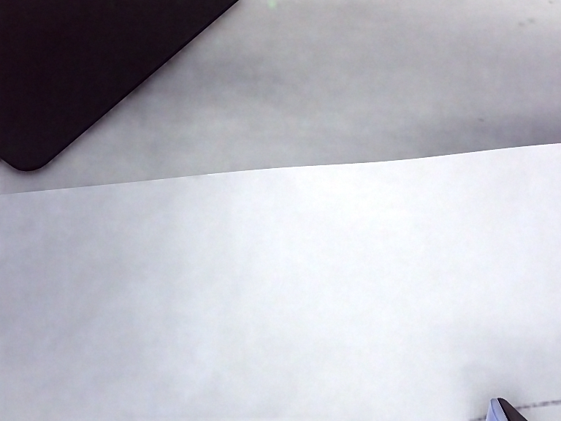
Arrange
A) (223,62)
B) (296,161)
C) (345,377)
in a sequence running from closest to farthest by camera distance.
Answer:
(345,377) → (296,161) → (223,62)

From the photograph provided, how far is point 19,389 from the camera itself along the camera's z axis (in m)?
0.111

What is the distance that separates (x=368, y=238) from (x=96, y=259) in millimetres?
52

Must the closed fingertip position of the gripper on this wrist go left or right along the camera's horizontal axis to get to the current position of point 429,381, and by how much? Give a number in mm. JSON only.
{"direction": "right", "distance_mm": 37}

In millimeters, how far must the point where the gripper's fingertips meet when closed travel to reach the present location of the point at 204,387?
10

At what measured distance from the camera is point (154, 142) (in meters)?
0.192

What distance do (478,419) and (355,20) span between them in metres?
0.155

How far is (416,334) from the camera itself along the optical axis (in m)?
0.114

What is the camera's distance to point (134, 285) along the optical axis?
4.53 inches

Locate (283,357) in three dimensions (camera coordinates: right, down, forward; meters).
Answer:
(0.000, 0.027, 0.113)

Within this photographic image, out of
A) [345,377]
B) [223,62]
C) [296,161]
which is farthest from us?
[223,62]

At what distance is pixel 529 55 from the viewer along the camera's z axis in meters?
0.215

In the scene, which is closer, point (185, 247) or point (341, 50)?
point (185, 247)

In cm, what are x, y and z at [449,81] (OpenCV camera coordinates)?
(5.7, -4.4, 20.7)

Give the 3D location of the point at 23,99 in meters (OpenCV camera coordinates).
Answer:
(-0.083, -0.036, 0.197)

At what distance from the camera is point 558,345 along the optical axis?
0.114 meters

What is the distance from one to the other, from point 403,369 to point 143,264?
52mm

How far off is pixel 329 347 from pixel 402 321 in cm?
1.4

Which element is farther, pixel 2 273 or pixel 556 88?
pixel 556 88

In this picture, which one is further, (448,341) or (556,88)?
(556,88)

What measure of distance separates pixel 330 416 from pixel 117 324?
4.3 cm

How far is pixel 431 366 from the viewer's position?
0.372 ft

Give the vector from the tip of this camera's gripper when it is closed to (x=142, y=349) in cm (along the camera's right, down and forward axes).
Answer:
(-1.6, -1.0, 0.9)

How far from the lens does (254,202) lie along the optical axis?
11.8 cm

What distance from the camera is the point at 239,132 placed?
194mm

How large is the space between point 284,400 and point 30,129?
0.126 m
